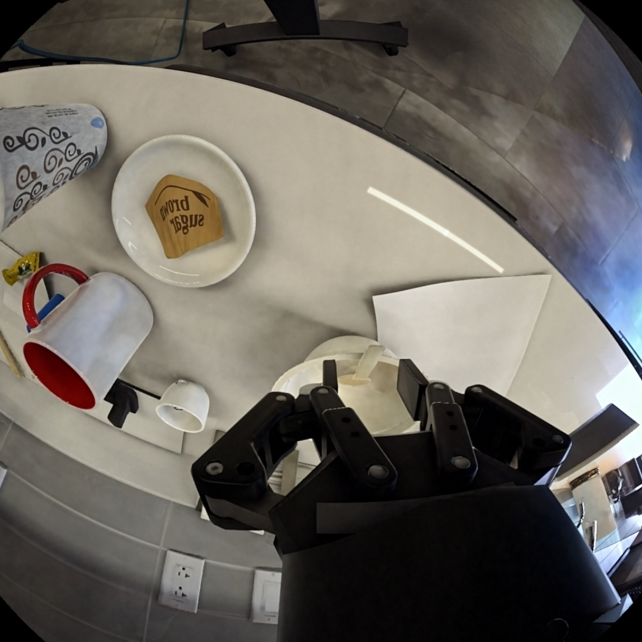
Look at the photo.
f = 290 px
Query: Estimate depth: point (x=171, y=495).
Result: 16.3 inches or so.
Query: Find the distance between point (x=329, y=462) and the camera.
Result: Approximately 3.3 inches.
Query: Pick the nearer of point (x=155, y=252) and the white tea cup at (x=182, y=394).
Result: Point (x=155, y=252) is closer.
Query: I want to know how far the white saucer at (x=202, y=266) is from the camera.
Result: 8.4 inches.
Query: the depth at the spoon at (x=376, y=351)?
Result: Maybe 7.2 inches.
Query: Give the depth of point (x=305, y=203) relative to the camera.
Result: 7.6 inches, roughly.
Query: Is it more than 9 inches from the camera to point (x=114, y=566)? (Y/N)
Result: Y
